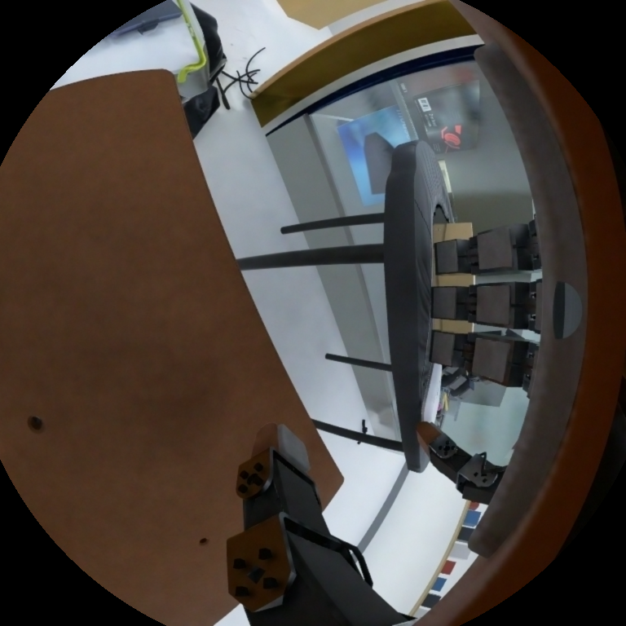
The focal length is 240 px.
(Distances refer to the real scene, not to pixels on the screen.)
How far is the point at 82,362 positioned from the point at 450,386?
36.6 cm

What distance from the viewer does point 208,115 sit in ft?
1.153

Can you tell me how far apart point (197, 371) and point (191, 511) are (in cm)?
13.4

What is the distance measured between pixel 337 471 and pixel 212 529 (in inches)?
8.68

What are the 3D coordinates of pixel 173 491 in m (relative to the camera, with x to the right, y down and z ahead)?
(-0.110, 0.141, 0.127)

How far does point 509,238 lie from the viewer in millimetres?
112

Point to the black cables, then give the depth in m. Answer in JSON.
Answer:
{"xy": [239, 79], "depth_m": 0.409}

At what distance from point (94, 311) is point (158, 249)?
0.186 feet

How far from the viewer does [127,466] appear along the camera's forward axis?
10.4cm

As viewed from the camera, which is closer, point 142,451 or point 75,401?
point 75,401

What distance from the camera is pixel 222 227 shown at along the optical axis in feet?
0.530

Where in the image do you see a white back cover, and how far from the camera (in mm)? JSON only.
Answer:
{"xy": [431, 411], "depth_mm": 199}

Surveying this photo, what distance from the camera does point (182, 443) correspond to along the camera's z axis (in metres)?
0.140

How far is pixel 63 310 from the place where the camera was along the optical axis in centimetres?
8.0

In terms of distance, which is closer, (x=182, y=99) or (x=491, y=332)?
(x=491, y=332)

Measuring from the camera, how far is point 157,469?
12.1 cm

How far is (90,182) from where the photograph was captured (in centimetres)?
8.1

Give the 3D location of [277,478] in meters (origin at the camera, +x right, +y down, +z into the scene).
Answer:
(-0.014, 0.066, 0.078)

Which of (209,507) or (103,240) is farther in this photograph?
(209,507)
